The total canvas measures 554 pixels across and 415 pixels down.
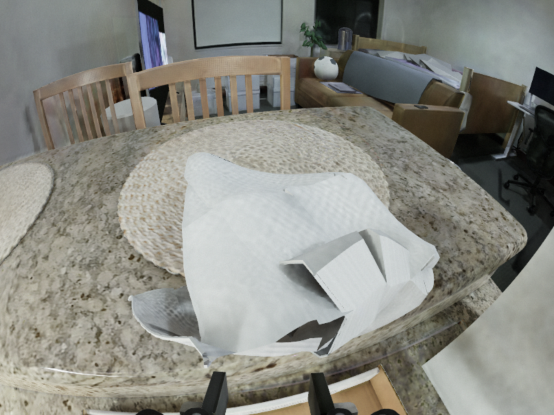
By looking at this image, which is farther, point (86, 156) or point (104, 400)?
point (86, 156)

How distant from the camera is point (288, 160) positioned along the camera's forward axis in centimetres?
39.5

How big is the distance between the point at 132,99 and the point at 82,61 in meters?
1.22

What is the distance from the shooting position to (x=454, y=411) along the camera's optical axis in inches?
8.03

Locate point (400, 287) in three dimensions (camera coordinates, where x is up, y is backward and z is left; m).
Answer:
(-0.042, -0.125, -0.064)

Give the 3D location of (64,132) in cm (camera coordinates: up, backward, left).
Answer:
(38.3, -106.2, 112.1)

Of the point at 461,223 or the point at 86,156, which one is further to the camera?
the point at 86,156

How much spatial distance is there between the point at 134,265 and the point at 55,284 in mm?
100

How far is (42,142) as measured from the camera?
852 millimetres

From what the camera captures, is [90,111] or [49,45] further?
[90,111]

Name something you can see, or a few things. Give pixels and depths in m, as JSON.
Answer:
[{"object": "chair", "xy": [62, 84], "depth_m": 0.763}, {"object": "white towel", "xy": [286, 291], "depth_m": 0.090}, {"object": "round placemat", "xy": [4, 215], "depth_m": 0.275}]

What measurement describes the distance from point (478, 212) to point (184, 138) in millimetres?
498

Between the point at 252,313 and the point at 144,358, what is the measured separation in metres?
0.16

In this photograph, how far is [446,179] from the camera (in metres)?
0.38

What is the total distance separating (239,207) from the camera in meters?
0.14

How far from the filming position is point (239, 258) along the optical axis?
0.11 metres

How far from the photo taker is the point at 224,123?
501mm

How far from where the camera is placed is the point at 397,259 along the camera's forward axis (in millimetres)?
126
